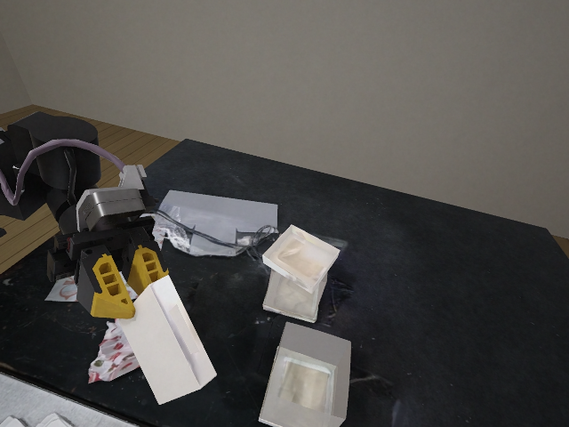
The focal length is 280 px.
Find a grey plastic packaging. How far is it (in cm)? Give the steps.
Position in the image: (207, 211)
Edges: (157, 210), (277, 227)
Size in pixels = √((277 − 157)² + (227 − 210)²) = 121 px
Real size ≈ 29.7 cm
Distance = focal length × real size ÷ size in pixels = 280 × 29.7 ÷ 121 = 68.7 cm
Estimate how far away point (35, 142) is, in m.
0.272
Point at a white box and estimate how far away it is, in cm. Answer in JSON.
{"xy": [268, 307], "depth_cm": 50.8}
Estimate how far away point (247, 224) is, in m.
0.687
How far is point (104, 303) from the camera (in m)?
0.262
